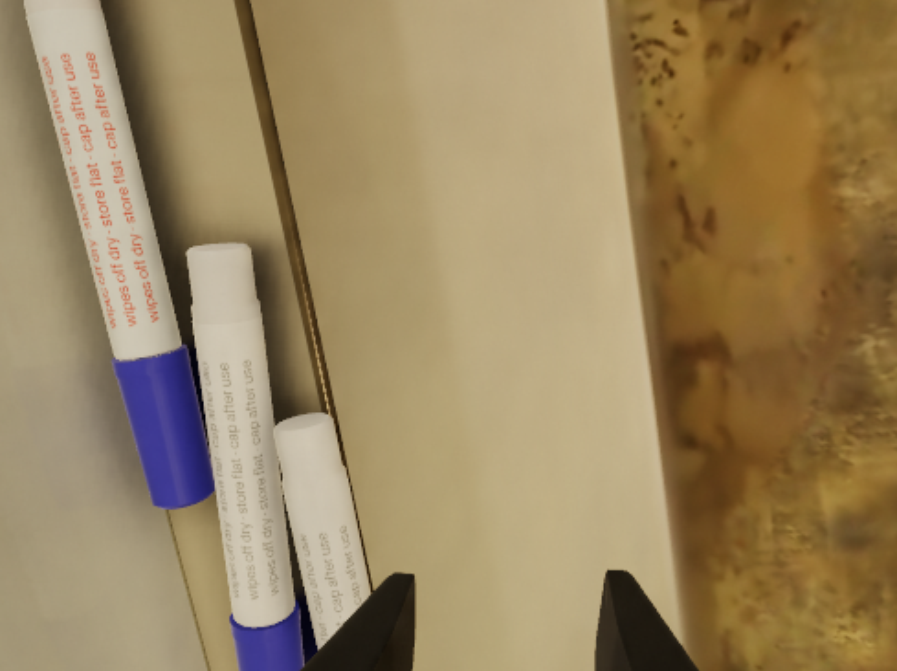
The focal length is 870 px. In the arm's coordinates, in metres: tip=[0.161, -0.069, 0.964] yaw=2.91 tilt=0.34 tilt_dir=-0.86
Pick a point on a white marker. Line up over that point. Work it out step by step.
White marker: at (307, 492)
Where the gripper would land: (772, 167)
Offset right in the picture ≈ -0.072 m
Offset up in the picture ≈ -0.033 m
Picture right, in the arm's axes = (cos(yaw), sin(yaw)) = (cos(2.91), sin(2.91)) = (-0.973, 0.230)
Picture up, in the arm's axes = (-sin(yaw), cos(yaw)) = (-0.230, -0.973)
Move = offset right * picture right + offset up * picture up = -0.072 * (-0.973, 0.230) + (-0.033) * (-0.230, -0.973) = (0.078, 0.016) m
Goal = tip + move = (0.161, -0.069) + (0.078, 0.016) = (0.239, -0.053) m
Length of the move = sqrt(0.078^2 + 0.016^2) = 0.080 m
Lined up before the move (within 0.02 m)? 0.080 >= 0.02, so no
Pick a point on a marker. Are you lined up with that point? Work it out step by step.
Marker: at (107, 193)
Where the gripper would land: (772, 167)
Offset right in the picture ≈ -0.126 m
Offset up in the picture ≈ 0.033 m (measured parallel to the ground, though from here the point appears below the landing spot)
Picture right, in the arm's axes = (cos(yaw), sin(yaw)) = (cos(2.91), sin(2.91)) = (-0.973, 0.230)
Picture up, in the arm's axes = (-sin(yaw), cos(yaw)) = (-0.230, -0.973)
Move = offset right * picture right + offset up * picture up = -0.126 * (-0.973, 0.230) + 0.033 * (-0.230, -0.973) = (0.115, -0.061) m
Goal = tip + move = (0.161, -0.069) + (0.115, -0.061) = (0.276, -0.130) m
Length of the move = sqrt(0.115^2 + (-0.061)^2) = 0.130 m
Lined up (within 0.02 m)? 0.130 >= 0.02, so no
